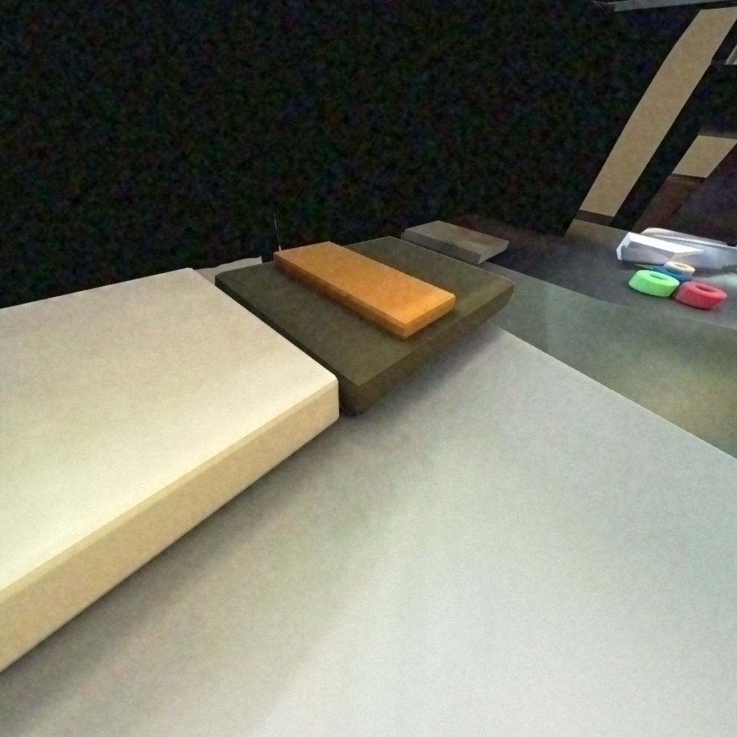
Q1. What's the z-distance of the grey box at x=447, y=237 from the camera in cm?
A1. 34.7 cm.

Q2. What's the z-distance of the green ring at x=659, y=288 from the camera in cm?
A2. 27.8 cm.

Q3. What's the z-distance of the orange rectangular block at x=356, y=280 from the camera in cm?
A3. 16.5 cm.

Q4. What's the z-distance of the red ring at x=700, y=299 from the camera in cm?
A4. 26.5 cm.

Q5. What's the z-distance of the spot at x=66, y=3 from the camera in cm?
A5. 34.5 cm.

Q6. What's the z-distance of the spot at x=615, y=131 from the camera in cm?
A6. 35.0 cm.

